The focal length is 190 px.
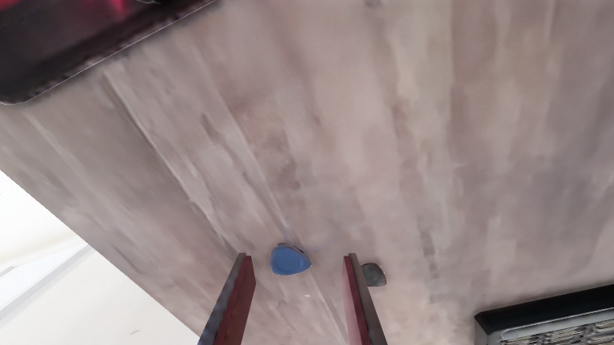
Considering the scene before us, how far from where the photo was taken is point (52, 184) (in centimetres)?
10.6

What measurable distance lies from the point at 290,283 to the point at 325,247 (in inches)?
1.81

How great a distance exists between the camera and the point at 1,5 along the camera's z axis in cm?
7.1

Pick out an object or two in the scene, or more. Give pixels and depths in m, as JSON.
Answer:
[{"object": "blue pry pick", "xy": [281, 254], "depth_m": 0.131}]

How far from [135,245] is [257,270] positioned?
3.23 inches

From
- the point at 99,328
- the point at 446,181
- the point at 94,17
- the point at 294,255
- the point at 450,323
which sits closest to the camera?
the point at 94,17

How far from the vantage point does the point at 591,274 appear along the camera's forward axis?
5.93 inches

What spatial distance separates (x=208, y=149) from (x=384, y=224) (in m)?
0.114

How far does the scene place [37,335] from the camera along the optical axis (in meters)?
0.461

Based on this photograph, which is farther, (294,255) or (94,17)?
(294,255)

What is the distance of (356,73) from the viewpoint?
8.6cm

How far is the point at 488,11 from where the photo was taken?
77 mm

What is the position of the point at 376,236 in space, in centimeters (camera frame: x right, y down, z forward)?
(4.7, 4.3, 12.8)

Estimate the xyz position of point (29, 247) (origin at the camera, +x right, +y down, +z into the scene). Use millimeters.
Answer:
(-1627, 439, 1116)

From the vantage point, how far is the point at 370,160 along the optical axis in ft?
0.342

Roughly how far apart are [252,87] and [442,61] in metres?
0.086

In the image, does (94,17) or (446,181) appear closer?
(94,17)

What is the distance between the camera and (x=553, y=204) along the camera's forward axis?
0.394ft
